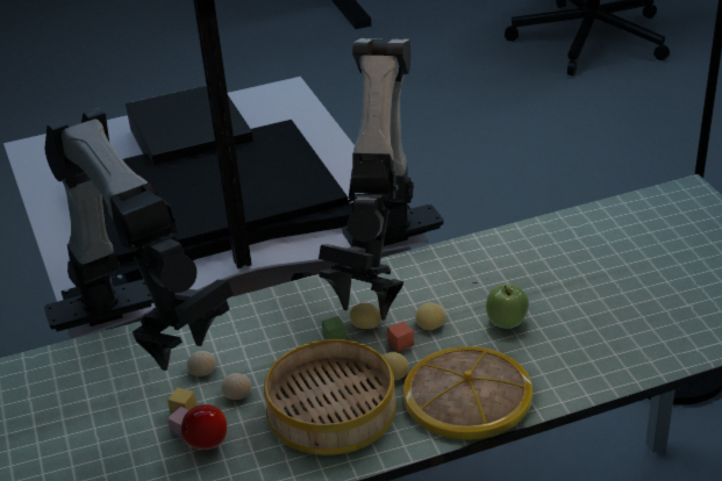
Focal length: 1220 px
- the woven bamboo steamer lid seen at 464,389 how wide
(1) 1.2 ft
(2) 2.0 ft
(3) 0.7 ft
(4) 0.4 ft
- 3
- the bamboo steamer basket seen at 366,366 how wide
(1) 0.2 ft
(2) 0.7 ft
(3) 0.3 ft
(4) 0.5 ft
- 2
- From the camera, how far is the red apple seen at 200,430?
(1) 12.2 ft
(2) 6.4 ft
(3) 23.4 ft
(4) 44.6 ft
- 2
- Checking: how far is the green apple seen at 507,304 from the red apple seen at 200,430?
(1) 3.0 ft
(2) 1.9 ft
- 2
